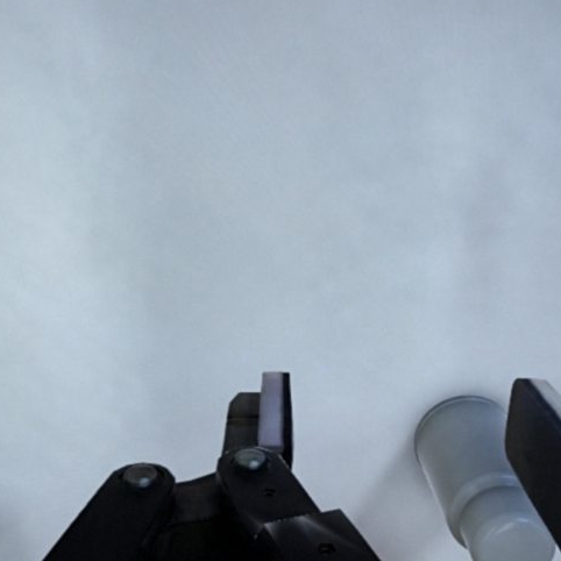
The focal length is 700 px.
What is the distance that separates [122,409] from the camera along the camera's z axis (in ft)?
1.009

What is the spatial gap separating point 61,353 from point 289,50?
0.517 feet

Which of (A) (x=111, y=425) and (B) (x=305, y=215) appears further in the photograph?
(A) (x=111, y=425)

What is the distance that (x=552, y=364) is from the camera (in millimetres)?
300

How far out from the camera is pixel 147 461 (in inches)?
12.45

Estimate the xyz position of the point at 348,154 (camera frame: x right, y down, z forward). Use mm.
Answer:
(26, -49, 271)

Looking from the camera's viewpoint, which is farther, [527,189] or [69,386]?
[69,386]

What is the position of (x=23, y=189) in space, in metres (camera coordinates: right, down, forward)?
(-0.102, -0.036, 0.275)

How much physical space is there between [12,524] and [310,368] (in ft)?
0.530

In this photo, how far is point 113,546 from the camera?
0.330 feet

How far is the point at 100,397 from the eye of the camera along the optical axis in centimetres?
30.6

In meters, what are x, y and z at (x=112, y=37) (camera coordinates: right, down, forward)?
(-0.062, -0.090, 0.257)

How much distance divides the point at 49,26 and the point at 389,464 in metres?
0.230

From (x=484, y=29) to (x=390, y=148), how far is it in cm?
5.4

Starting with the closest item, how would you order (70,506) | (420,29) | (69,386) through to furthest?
(420,29) → (69,386) → (70,506)

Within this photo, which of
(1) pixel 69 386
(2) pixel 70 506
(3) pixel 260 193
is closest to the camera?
(3) pixel 260 193

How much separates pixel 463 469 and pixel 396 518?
74 mm

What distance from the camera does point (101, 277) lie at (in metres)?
0.287

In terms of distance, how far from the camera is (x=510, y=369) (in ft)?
0.985

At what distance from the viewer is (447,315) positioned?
292mm

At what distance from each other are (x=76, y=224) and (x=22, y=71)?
0.201 ft

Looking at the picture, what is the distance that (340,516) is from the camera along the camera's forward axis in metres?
0.101

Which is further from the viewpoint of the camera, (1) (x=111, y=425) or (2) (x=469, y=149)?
(1) (x=111, y=425)
